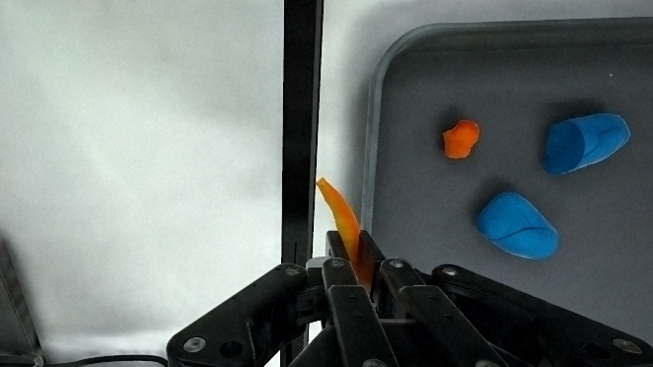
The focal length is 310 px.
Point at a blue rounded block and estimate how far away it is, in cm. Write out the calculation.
Pixel: (517, 219)
Edge pixels: (489, 202), (545, 258)
Apparent size = √((545 - 489)² + (258 - 202)²) = 79 px
True size ≈ 5.2 cm
Depth = focal length × true size / apparent size = 310 × 5.2 / 79 = 20.4 cm
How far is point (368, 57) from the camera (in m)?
0.183
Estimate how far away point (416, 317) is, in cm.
9.2
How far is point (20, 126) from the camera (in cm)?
19.9
